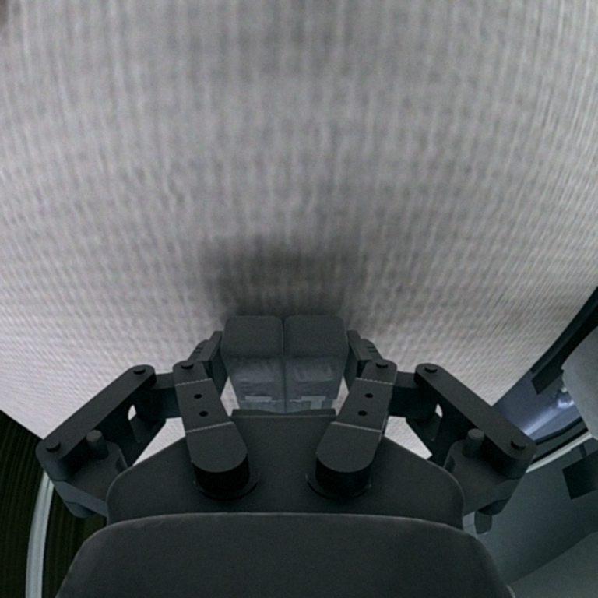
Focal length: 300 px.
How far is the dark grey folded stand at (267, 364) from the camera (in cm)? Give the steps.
Physical size ≈ 5.6 cm
Edge pixels: (224, 365), (345, 364)
Apparent size = √((345 - 224)² + (365 - 364)²) = 121 px
Depth = focal length × physical size / apparent size = 300 × 5.6 / 121 = 13.9 cm
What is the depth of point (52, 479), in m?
0.052
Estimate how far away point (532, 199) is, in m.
0.109
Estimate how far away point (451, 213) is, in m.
0.116
